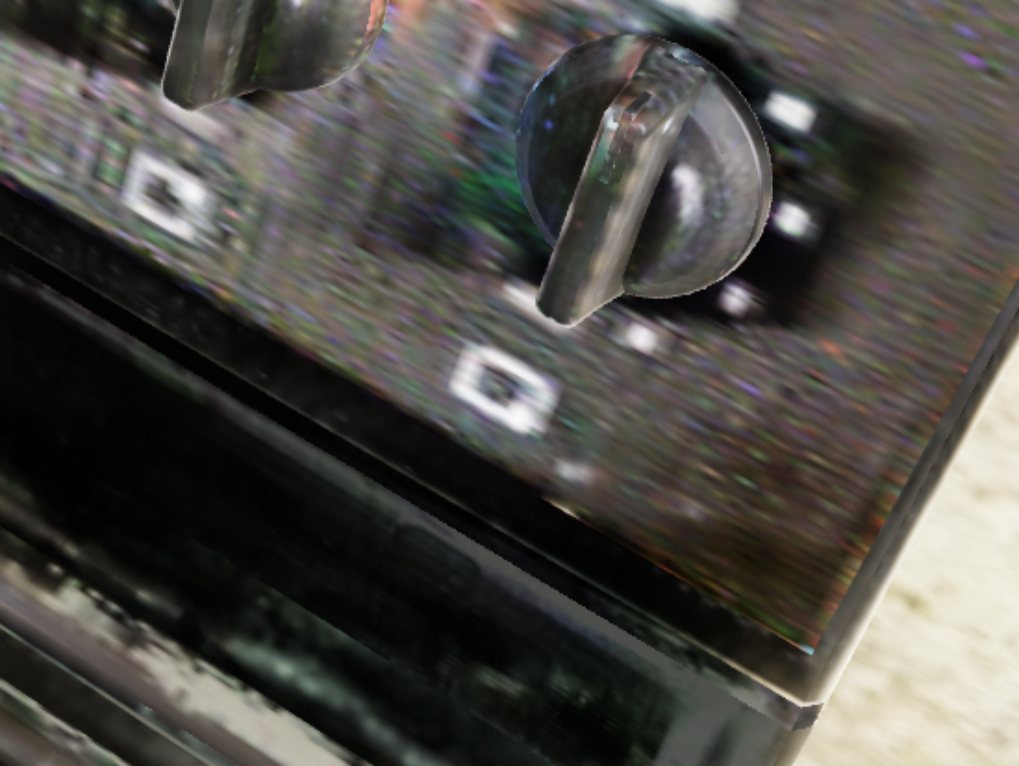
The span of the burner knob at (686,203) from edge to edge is 4.2 cm.
